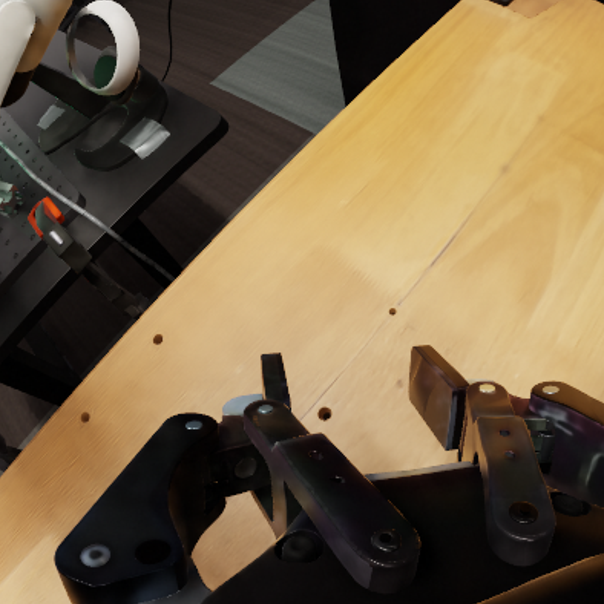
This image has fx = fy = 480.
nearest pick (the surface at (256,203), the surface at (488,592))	The surface at (488,592)
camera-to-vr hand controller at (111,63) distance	15.2 inches
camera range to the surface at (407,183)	13.6 inches
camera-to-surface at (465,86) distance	14.7 inches
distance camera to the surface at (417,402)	6.4 inches
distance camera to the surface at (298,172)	14.5 inches
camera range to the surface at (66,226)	16.5 inches
